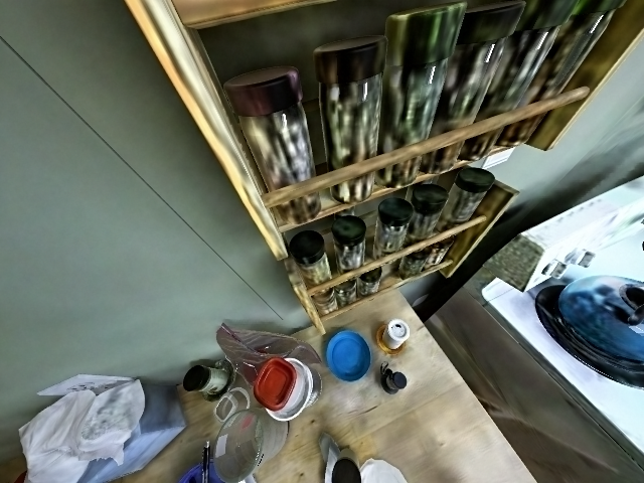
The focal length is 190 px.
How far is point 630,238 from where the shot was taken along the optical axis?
616mm

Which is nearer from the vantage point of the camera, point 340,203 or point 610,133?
point 340,203

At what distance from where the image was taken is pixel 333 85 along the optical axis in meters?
0.109

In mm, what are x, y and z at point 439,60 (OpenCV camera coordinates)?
(71, -109, 112)

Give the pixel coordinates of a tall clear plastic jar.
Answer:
(233,442)

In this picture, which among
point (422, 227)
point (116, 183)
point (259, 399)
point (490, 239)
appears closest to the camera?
point (116, 183)

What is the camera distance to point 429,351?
495mm

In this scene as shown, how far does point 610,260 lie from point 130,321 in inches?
49.04

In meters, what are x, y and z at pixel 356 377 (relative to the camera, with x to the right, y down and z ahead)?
(0.085, 0.336, 0.458)

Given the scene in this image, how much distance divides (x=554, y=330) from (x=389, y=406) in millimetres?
474

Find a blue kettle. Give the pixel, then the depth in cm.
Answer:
(595, 298), 43.2 cm

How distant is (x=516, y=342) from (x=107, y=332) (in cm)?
90.8

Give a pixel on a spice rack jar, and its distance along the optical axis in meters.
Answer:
(270, 101), 0.096 meters

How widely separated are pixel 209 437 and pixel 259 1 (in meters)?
0.726

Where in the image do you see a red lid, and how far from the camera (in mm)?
[273, 377], 330 mm

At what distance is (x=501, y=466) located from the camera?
1.195 ft

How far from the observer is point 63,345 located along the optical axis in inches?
10.92

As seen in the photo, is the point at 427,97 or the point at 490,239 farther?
the point at 490,239

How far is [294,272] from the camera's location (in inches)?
8.51

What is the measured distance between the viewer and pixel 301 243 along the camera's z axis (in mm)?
222

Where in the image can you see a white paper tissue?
(78, 434)

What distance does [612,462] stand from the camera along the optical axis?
40.3 cm
